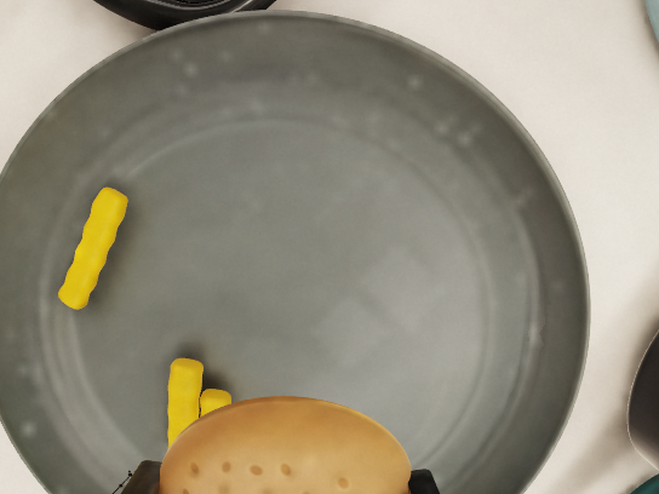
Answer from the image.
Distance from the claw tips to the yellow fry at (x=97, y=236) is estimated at 11.6 cm.
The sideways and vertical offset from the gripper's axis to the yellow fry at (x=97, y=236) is 7.8 cm to the left and 6.2 cm up.
